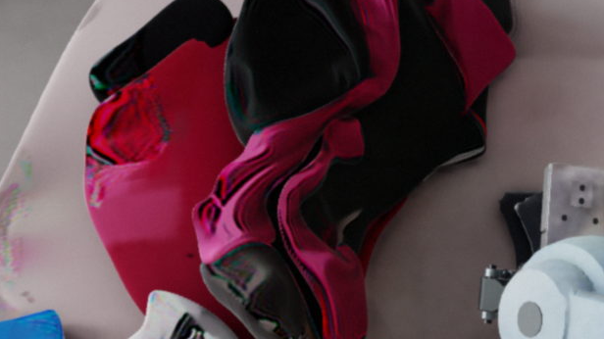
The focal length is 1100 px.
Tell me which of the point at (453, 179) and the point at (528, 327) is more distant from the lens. point at (453, 179)
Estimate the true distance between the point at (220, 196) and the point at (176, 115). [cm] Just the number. 18.1
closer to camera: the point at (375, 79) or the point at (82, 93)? point at (375, 79)
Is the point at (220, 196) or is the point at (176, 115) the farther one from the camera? point at (176, 115)
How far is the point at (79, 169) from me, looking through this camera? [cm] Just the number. 110.5
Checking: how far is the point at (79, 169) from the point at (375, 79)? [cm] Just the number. 31.8
